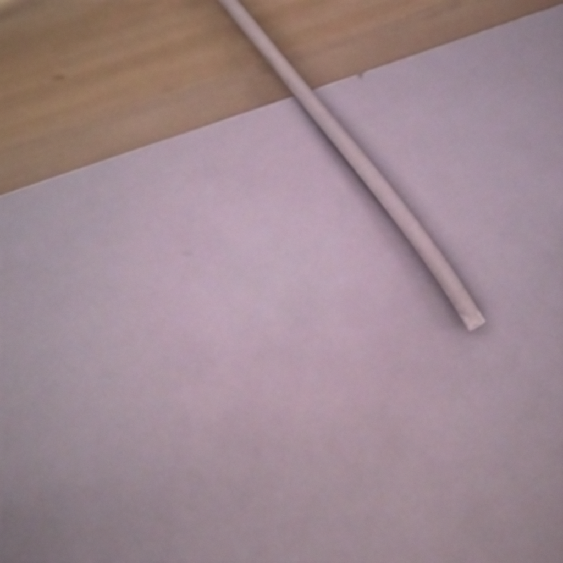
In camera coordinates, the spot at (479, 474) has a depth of 30.2 centimeters.
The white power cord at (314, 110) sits 33.6 centimeters from the camera.
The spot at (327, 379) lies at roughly 31.4 centimeters from the camera.
